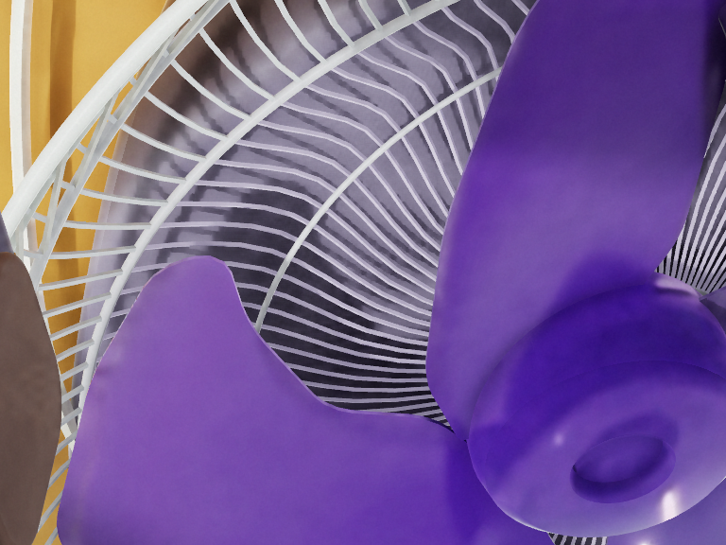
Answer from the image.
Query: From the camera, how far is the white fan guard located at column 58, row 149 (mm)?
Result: 235
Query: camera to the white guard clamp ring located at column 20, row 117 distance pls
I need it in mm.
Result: 304
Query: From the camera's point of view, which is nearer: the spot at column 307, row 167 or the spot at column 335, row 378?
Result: spot at column 307, row 167
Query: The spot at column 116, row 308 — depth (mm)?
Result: 346
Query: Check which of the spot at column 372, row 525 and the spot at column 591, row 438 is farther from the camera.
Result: spot at column 372, row 525
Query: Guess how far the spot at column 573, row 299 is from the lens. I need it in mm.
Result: 319
